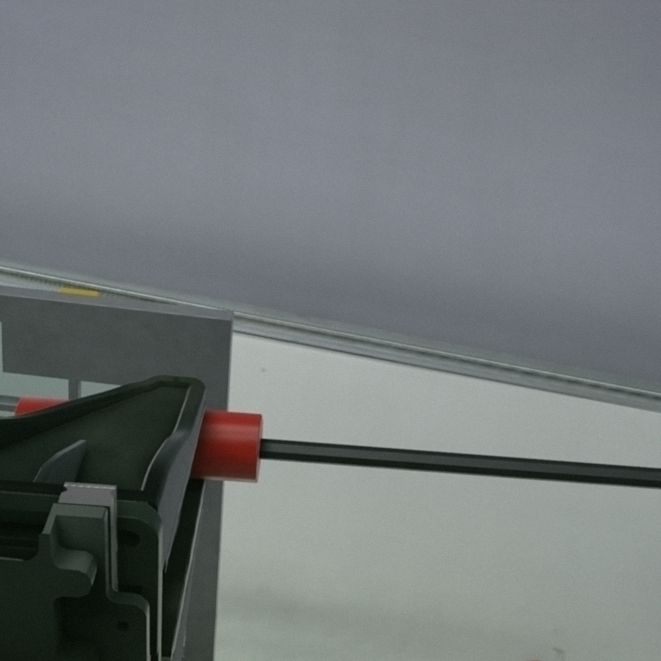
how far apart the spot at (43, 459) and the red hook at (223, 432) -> 0.046 meters
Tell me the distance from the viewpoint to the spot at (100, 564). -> 0.281 meters
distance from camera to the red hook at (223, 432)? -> 0.370 meters
